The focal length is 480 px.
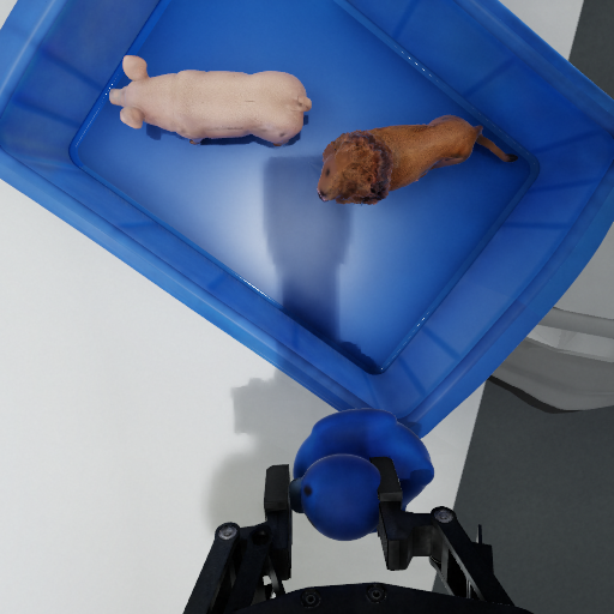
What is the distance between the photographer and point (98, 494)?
30.2cm

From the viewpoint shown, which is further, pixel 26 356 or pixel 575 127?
pixel 26 356

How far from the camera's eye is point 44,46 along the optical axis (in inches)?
7.73

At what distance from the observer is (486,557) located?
5.17 inches

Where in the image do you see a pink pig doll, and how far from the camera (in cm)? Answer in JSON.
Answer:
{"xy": [233, 115], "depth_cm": 22.0}

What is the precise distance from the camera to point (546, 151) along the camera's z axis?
0.255 m

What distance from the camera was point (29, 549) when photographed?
1.006 feet

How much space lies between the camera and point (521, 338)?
8.70 inches

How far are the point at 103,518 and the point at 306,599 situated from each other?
236mm

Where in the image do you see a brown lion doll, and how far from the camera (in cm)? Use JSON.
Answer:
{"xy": [348, 175], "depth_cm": 20.3}

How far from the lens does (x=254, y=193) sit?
270 millimetres

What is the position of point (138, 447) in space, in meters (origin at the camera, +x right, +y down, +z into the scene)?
(-0.104, 0.087, 0.297)

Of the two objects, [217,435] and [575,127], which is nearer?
[575,127]

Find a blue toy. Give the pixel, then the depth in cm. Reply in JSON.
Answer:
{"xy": [342, 458], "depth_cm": 16.0}

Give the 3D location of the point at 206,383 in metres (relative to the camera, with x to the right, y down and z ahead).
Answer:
(-0.061, 0.046, 0.292)

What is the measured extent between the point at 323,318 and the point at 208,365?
7.5cm

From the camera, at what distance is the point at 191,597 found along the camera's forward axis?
4.81 inches

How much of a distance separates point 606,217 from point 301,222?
0.149 m

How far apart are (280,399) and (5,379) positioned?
0.540ft

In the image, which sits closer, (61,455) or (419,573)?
(61,455)
